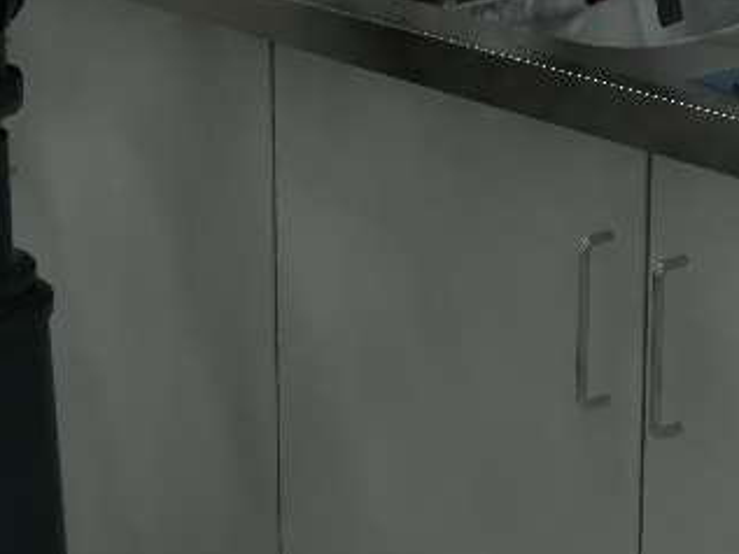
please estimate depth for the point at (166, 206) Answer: 2.34 m
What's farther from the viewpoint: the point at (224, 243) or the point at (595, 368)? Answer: The point at (224, 243)
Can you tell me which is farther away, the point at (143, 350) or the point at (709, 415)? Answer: The point at (143, 350)
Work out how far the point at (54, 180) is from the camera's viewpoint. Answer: 2.46 m
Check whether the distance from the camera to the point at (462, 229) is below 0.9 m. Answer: No
